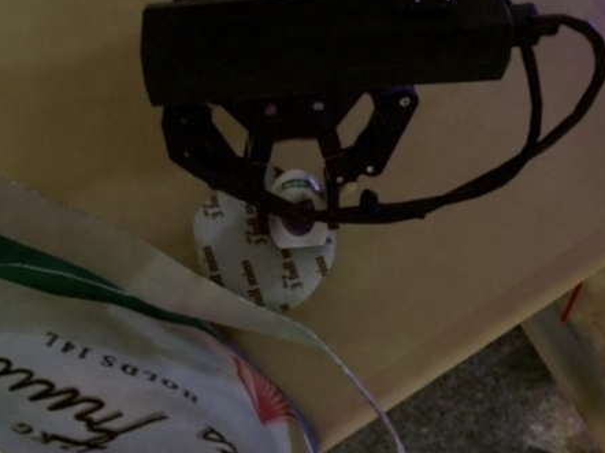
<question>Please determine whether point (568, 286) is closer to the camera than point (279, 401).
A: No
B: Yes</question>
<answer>A</answer>
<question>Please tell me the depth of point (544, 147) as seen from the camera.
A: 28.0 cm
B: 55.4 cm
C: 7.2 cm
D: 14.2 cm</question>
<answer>A</answer>
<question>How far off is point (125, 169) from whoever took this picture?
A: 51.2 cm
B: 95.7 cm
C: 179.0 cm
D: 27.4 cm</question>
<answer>A</answer>
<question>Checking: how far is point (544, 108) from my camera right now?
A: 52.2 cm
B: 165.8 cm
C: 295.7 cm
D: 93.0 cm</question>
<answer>A</answer>
